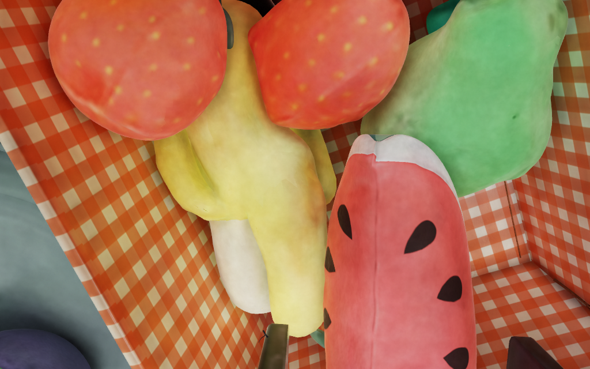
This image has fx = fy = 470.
<question>How far must the end effector travel sideways and vertically to aim directly at the spot at pixel (x=167, y=141)? No need to be exact.</question>
<answer>8 cm to the left / 7 cm up.</answer>
<question>If the end effector should aim straight at the spot at pixel (x=245, y=292), what in-plane move is needed? No need to be exact.</question>
<answer>5 cm to the left / 1 cm up.</answer>
<question>How far left or right of the fingertips is the spot at pixel (x=22, y=266)? No need to be exact.</question>
<answer>18 cm to the left.</answer>
<question>After going 1 cm forward, am I still short of the spot at pixel (x=245, y=292)?</question>
<answer>Yes.</answer>
<question>how far in front of the tool tip is the spot at pixel (x=22, y=266), along the approach
No need to be exact.</question>
<answer>8 cm.</answer>
<question>How far forward until the jaws are level with the spot at pixel (x=167, y=141)? No need to be exact.</question>
<answer>2 cm.</answer>
